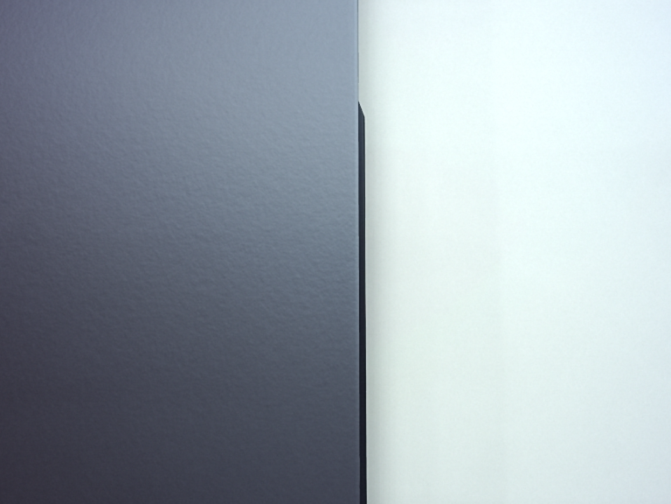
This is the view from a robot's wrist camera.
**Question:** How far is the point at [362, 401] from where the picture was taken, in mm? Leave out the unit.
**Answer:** 161

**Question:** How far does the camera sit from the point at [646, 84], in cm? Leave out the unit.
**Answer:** 19.4

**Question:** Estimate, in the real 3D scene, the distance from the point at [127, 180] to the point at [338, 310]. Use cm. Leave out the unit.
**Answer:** 4.3

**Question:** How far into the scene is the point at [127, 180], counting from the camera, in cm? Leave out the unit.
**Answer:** 17.0

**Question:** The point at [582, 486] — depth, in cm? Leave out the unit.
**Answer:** 17.9

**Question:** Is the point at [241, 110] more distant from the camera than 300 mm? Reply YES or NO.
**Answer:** NO.

